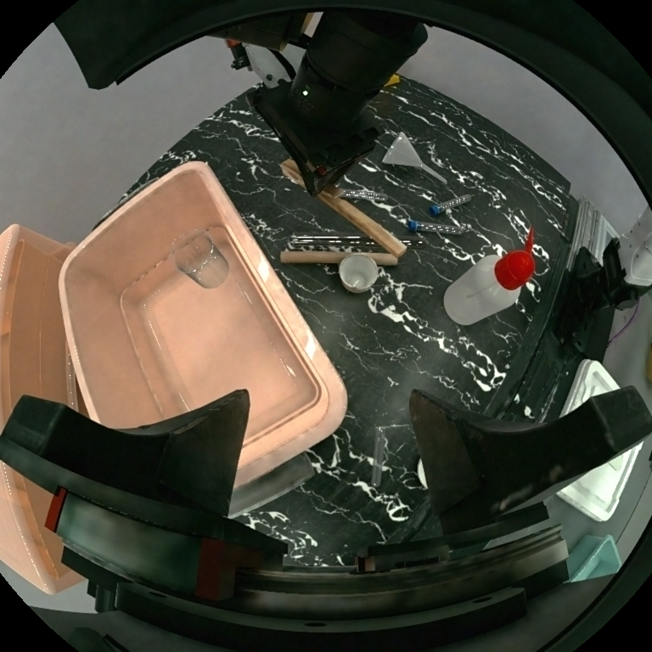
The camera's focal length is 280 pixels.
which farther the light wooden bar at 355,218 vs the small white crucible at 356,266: The small white crucible
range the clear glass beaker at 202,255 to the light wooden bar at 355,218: 0.215 m
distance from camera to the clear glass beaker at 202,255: 0.347 m
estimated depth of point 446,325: 0.345 m
